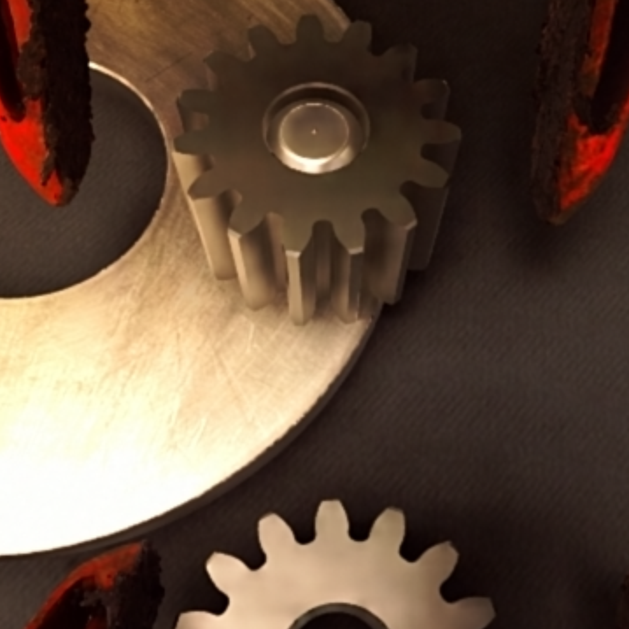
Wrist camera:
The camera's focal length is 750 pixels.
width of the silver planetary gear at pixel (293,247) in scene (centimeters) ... 4.1
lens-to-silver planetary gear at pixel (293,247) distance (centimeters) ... 10.3
